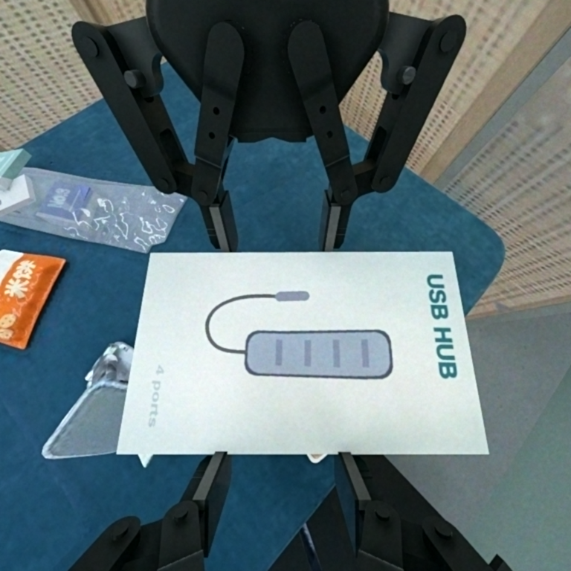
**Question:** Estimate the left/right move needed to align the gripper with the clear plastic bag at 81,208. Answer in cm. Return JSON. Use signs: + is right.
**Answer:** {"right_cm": -28.7}

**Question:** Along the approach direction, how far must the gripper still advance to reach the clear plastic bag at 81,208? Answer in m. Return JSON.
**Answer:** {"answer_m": 0.186}

